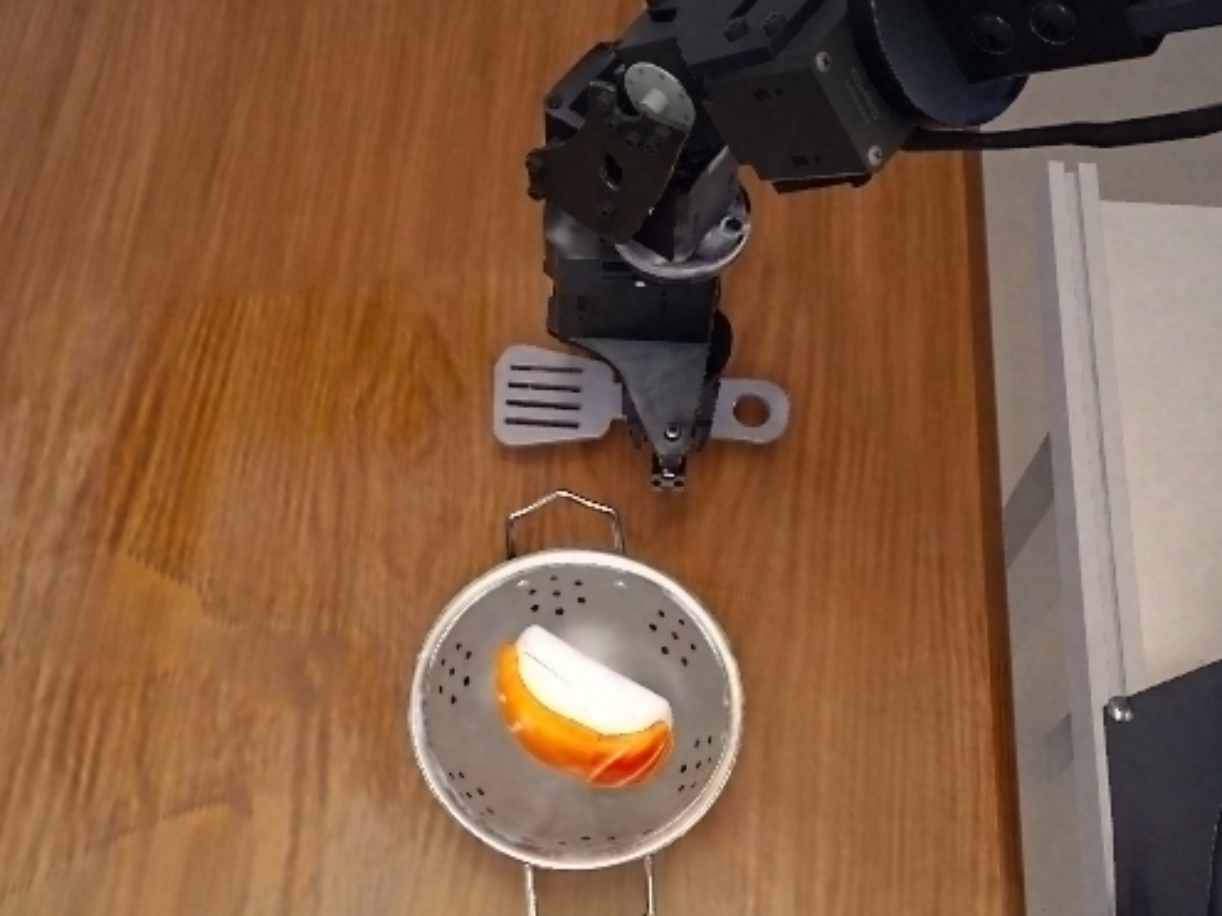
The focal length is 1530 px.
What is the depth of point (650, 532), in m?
0.51
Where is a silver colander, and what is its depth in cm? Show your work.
Location: (549, 798)
Opposite edges: (457, 592), (681, 834)
Apparent size = sqrt((681 - 457)^2 + (834 - 592)^2) = 330 px
True size: about 9.6 cm
Depth = focal length * true size / apparent size = 1530 * 9.6 / 330 = 44.5 cm
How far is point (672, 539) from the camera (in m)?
0.51
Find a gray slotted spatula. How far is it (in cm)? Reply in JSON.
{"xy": [593, 413], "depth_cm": 50.7}
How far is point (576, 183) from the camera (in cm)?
39.1
